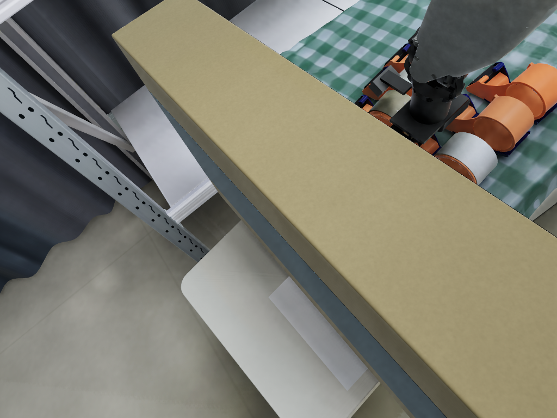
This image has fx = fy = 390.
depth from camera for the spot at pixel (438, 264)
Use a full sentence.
The spot at pixel (438, 264) appears at a camera distance of 10 inches.

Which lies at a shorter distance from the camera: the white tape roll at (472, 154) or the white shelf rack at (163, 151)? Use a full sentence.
Comparing the white tape roll at (472, 154) with the white shelf rack at (163, 151), the nearer to the camera is the white tape roll.

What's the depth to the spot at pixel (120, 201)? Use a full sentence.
The camera is separated from the spot at pixel (120, 201) by 32 inches.

